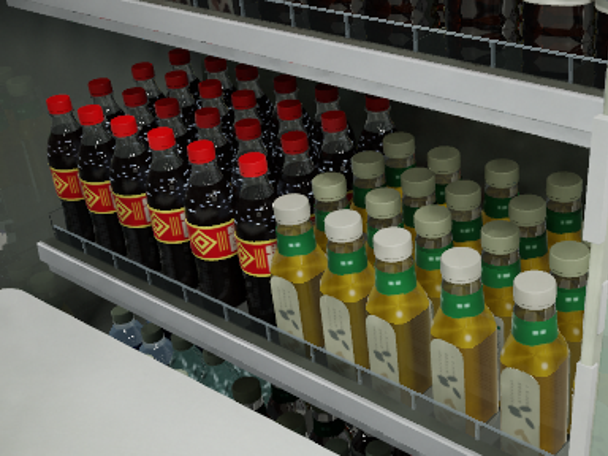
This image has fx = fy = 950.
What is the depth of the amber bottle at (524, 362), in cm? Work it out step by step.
Actual size ≈ 6.2 cm
Edges: (500, 362), (568, 362)
Apparent size = 568 - 500 = 68 px
Depth = focal length * actual size / apparent size = 950 * 6.2 / 68 = 86.6 cm
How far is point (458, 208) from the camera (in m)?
0.997
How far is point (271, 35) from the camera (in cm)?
91.3
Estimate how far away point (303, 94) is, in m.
1.416
